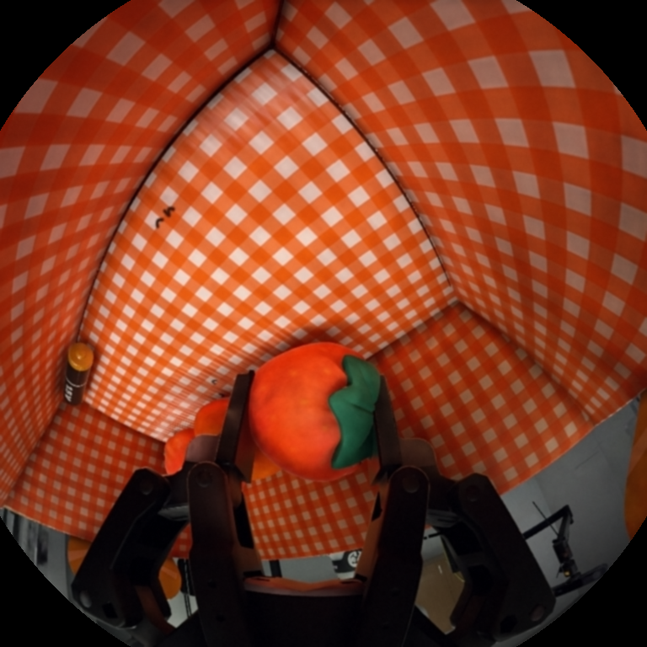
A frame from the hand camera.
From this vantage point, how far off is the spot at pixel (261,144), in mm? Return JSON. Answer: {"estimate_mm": 59}
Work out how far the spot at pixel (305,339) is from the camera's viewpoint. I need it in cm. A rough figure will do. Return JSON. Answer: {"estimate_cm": 11}
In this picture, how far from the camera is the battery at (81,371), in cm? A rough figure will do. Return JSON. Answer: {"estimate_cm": 8}
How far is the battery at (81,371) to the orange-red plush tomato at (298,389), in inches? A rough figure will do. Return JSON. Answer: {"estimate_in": 4}
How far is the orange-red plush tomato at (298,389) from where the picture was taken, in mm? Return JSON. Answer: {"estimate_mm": 75}
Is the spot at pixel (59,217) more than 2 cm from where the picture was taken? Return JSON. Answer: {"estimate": true}
